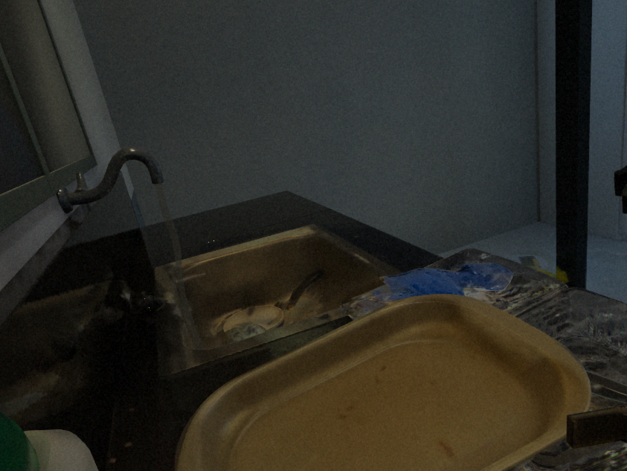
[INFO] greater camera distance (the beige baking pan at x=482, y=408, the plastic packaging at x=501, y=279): the plastic packaging
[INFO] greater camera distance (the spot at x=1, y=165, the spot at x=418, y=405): the spot at x=1, y=165
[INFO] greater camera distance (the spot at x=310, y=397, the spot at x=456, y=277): the spot at x=456, y=277
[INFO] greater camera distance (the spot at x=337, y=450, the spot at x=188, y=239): the spot at x=188, y=239
